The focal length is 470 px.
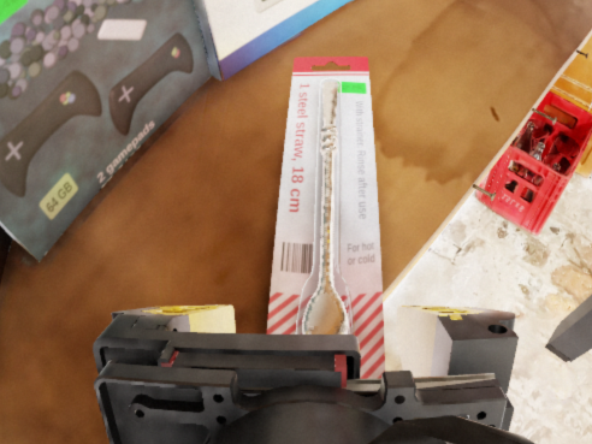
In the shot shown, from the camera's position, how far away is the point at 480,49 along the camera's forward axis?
330mm

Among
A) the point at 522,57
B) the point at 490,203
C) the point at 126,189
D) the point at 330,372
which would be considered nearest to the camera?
the point at 330,372

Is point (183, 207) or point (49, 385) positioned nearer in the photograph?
point (49, 385)

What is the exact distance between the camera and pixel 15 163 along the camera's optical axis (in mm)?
211

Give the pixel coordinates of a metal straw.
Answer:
(348,283)

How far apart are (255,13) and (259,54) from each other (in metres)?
0.035

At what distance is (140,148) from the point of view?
0.295 meters

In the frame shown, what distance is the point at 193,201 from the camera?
0.880 feet

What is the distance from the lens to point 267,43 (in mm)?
331

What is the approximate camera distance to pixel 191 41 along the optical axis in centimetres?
29.1

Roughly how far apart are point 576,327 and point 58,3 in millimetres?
579

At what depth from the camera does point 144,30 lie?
251mm

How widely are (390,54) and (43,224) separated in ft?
0.853

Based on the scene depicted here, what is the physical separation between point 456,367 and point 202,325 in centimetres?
8.3

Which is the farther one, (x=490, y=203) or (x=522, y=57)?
(x=490, y=203)

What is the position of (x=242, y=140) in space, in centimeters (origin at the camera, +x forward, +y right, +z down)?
(29.1, -3.3, -5.1)

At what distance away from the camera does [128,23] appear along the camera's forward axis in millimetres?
238

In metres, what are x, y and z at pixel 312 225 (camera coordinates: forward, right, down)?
(0.253, 0.009, 0.002)

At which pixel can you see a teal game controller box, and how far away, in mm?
(94, 49), 226 mm
